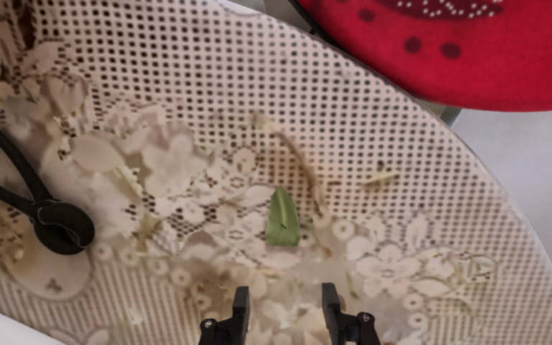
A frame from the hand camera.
- closer to camera (the spot at pixel [342, 12] vs the spot at pixel [365, 335]): spot at pixel [365, 335]
- viewer distance to the black pliers at [49, 231] (m): 0.221
- the black pliers at [49, 231]–the small pointed leaf at [290, 231] distance (m): 0.207
- depth at the spot at pixel [527, 20] (m): 0.200
- sensor-to-small pointed leaf at [290, 231] distance (m): 0.238
- the spot at pixel [463, 42] distance to camera (m): 0.204
